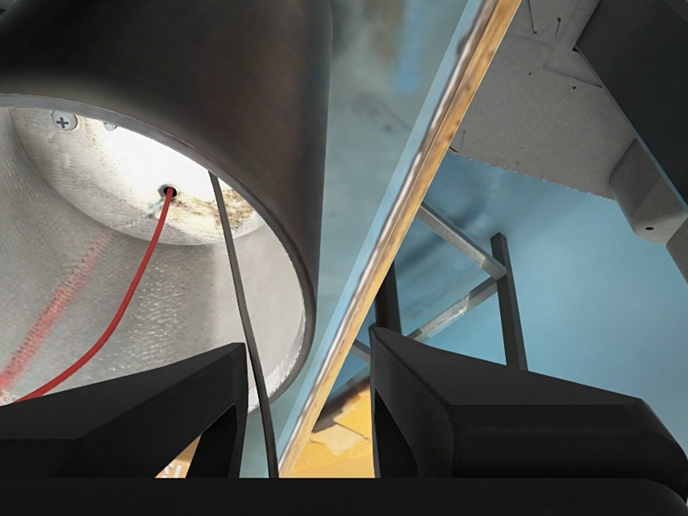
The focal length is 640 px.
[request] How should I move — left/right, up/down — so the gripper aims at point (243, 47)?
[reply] Left by 1.5 cm / up by 6.1 cm
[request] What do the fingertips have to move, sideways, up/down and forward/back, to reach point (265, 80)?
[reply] Left by 1.0 cm / up by 5.4 cm / forward by 2.9 cm
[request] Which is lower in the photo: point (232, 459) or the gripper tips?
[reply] Point (232, 459)
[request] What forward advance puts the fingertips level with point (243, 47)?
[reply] 3.3 cm
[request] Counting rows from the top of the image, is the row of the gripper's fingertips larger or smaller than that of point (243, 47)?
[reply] Larger
